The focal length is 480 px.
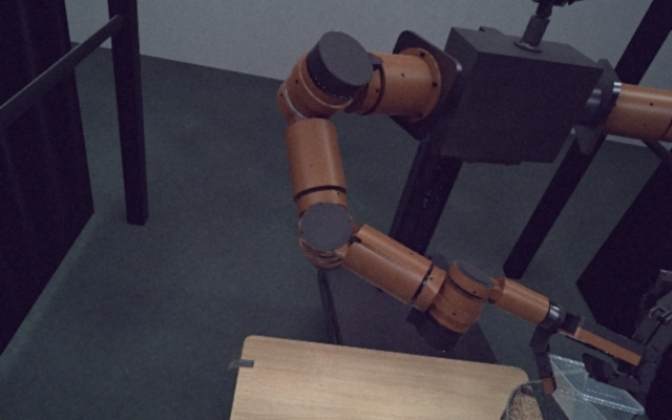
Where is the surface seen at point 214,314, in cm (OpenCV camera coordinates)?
(-52.3, 45.0, 207.0)

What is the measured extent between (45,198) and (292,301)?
3.566 ft

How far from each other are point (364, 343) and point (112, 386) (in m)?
0.932

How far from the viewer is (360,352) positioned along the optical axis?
1317 millimetres

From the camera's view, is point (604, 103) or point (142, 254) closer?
point (604, 103)

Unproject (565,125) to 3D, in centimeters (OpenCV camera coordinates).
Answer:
(57.6, -21.2, 120.6)

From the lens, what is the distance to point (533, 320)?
0.796 metres

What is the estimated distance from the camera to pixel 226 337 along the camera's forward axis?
6.530 ft

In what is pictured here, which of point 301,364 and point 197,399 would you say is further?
point 197,399

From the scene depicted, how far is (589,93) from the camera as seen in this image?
1158mm

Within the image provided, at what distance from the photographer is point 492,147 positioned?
1207 mm

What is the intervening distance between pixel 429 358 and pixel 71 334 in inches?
54.81

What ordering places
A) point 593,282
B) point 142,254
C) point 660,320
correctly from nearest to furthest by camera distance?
point 660,320 → point 142,254 → point 593,282

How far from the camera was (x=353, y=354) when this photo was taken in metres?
1.307

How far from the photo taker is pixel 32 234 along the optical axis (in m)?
1.787

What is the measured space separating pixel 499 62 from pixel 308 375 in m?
0.881

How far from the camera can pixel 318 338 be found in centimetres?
207.6
